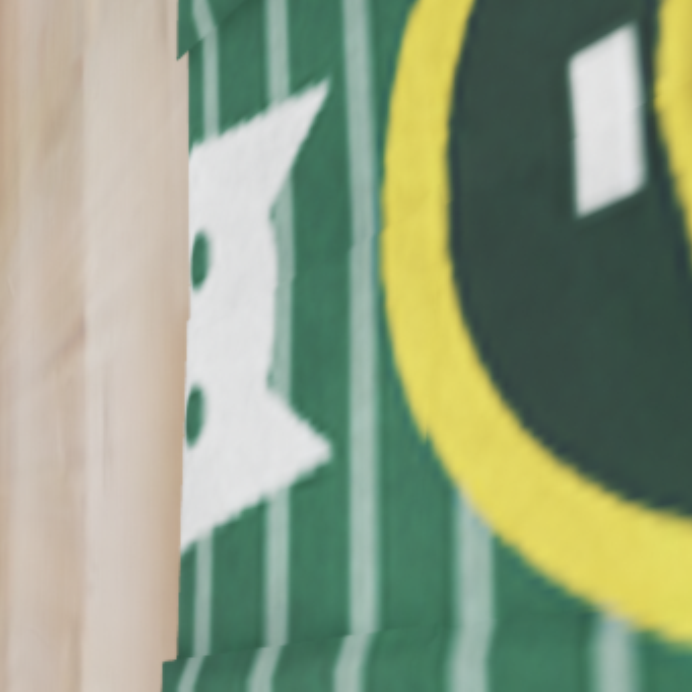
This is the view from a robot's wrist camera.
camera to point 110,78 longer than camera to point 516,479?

yep

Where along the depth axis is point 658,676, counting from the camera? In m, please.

0.148m

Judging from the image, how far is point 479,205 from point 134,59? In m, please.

0.174m

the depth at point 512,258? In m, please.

0.190m

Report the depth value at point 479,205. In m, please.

0.199m

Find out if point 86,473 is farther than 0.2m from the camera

yep

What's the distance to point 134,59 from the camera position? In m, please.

0.345m

